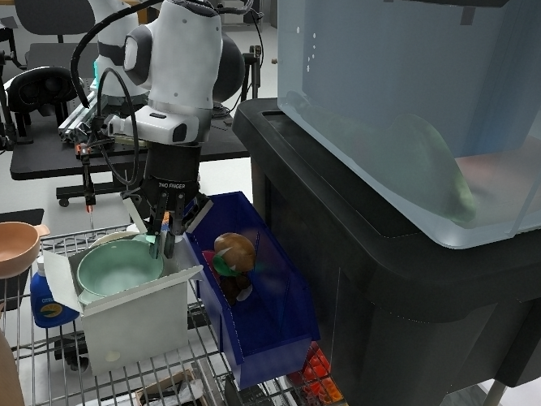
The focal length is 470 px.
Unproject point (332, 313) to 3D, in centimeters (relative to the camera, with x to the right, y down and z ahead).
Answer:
(8.8, 15.6, 65.4)

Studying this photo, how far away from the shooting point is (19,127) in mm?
1208

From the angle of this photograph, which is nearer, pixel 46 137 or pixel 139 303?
pixel 139 303

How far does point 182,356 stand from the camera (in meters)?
1.615

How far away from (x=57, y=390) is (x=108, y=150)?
0.819m

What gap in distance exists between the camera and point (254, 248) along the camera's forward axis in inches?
31.51

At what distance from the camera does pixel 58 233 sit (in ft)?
7.026

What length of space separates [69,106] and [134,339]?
3.250 feet

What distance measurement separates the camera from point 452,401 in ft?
3.761

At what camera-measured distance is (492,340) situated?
63.2 centimetres

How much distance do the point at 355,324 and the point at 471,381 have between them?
9.65 inches

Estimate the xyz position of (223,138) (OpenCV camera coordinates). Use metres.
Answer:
(-0.133, -0.182, 1.315)

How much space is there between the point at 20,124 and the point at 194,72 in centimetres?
81.9

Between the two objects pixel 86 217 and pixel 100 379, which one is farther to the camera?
pixel 86 217

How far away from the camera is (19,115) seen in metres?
1.192

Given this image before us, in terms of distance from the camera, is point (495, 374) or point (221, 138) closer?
point (495, 374)

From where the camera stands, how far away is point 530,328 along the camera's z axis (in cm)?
63.2
